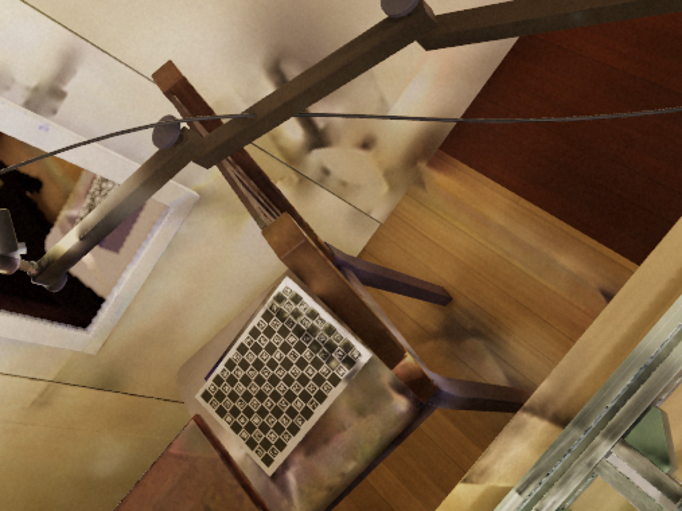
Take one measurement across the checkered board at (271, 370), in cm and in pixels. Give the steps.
True size: about 18.6 cm
Edges: (236, 340), (322, 413)
Size in the image = sqrt((322 - 236)^2 + (413 - 340)^2) = 113 px
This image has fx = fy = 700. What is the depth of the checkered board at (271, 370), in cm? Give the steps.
Depth = focal length * true size / size in the image = 700 * 18.6 / 113 = 115.2 cm
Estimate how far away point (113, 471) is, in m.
1.65
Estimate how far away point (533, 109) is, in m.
1.56
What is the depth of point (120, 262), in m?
1.29
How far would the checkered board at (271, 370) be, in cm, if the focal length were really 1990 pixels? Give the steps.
Depth = focal length * true size / size in the image = 1990 * 18.6 / 113 = 327.6 cm
